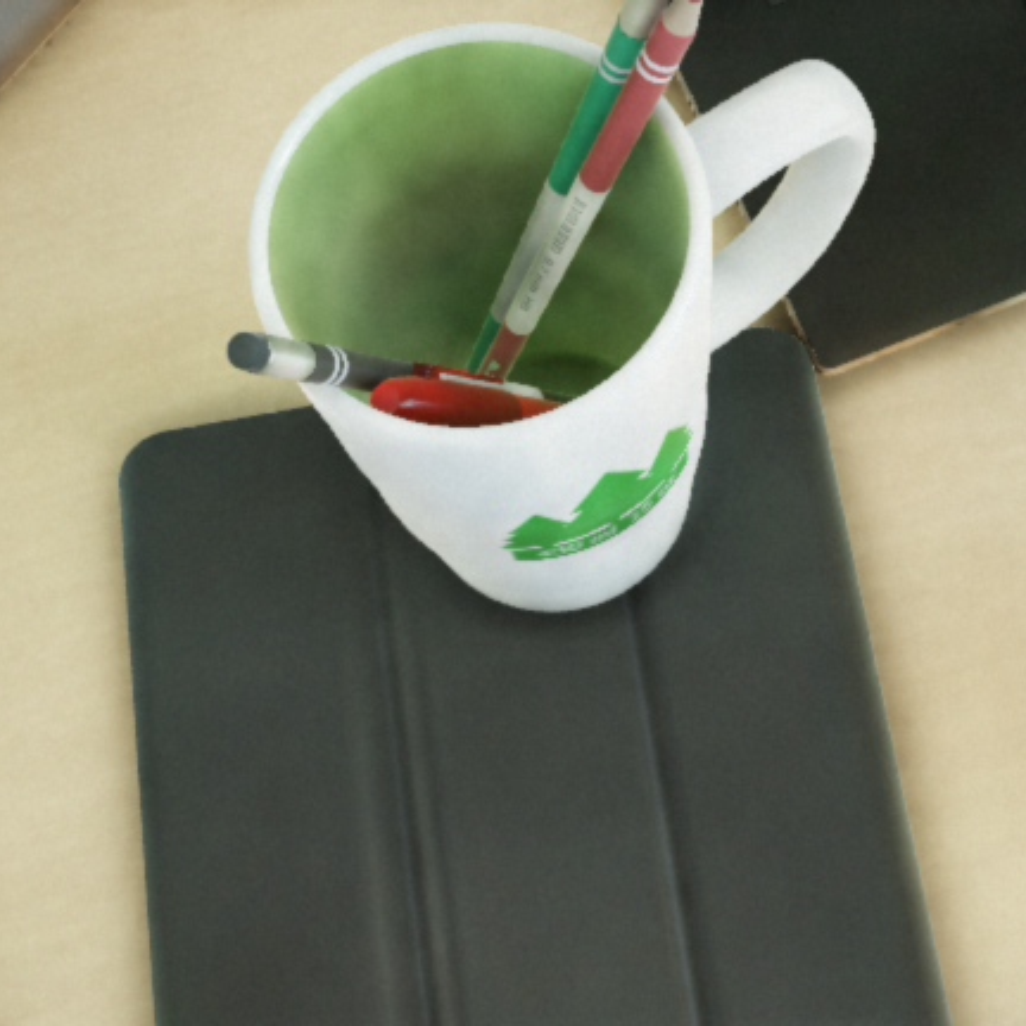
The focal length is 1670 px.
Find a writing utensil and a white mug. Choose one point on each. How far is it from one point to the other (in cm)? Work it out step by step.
Writing utensil: pixel (376, 369), depth ≈ 30.1 cm
White mug: pixel (590, 507), depth ≈ 33.9 cm
Gap across the image ≈ 4.7 cm
Depth gap = 33.9 - 30.1 = 3.8 cm
Total distance = √(gap across the image² + depth gap²) = √(4.7² + 3.8²) = 6.0 cm
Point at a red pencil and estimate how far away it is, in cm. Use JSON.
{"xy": [535, 300], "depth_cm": 36.4}
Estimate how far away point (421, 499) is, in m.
0.334
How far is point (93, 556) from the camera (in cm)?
47.0
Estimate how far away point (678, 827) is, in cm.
41.6
